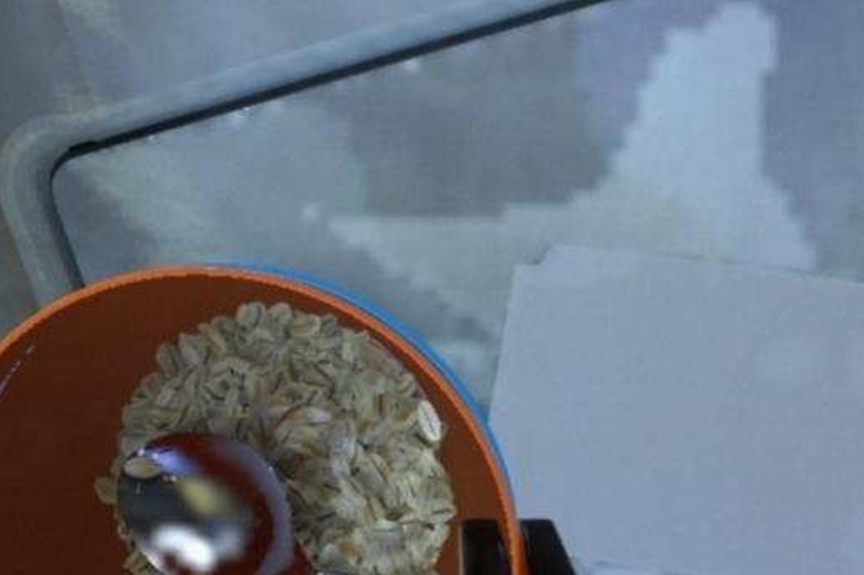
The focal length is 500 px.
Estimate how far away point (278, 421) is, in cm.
13.5
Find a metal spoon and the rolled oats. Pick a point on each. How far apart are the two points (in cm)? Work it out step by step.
Metal spoon: at (244, 527), depth ≈ 13.3 cm
Rolled oats: at (308, 333), depth ≈ 13.3 cm
Difference across the image ≈ 5.4 cm
Depth difference = 13.3 − 13.3 = 0.0 cm
Total distance = √(difference across the image² + depth difference²) = √(5.4² + 0.0²) = 5.4 cm
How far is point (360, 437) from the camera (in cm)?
13.3
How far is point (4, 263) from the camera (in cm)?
14.9
